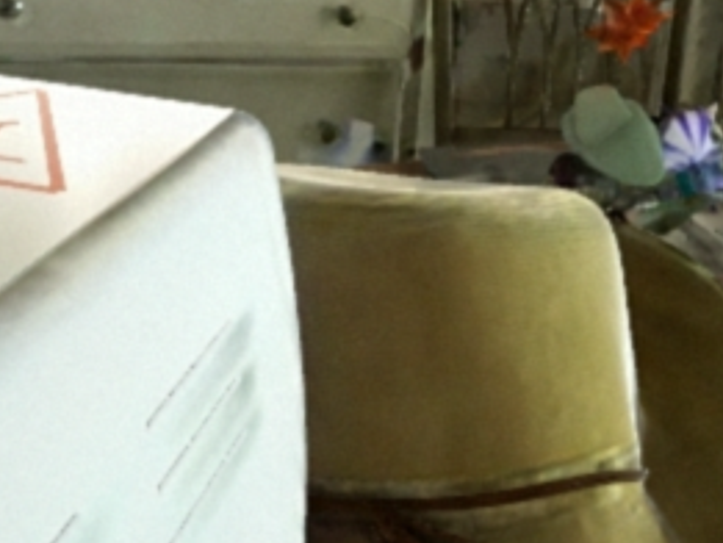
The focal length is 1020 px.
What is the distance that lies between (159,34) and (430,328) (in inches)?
49.56

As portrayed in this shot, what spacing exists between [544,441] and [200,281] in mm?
143

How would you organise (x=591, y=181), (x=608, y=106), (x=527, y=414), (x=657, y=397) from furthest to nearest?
1. (x=591, y=181)
2. (x=608, y=106)
3. (x=657, y=397)
4. (x=527, y=414)

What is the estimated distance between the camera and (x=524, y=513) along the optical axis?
0.959 ft

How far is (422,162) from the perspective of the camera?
722 millimetres

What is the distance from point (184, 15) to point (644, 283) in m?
1.139

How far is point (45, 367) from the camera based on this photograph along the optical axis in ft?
0.459

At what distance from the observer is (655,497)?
34.7 cm

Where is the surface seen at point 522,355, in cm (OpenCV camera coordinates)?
(4.6, 2.4, 29.0)

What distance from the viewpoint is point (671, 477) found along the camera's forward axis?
0.366 metres

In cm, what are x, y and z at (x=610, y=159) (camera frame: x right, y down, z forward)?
(11.9, -5.3, 47.4)

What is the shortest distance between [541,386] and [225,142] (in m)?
0.134

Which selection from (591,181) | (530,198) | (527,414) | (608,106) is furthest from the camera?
(591,181)

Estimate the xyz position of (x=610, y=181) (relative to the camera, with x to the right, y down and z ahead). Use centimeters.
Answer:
(12.6, -4.5, 50.5)

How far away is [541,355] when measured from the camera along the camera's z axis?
11.51 inches

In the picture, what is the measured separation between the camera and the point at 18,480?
135 millimetres

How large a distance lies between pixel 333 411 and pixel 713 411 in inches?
6.64

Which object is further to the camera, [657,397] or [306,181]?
[657,397]

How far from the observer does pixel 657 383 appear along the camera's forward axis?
0.413m

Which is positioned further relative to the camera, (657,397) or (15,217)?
(657,397)

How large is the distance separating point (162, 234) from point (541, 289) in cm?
15.2

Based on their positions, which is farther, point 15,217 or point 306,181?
point 306,181

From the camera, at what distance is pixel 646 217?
1.582 ft
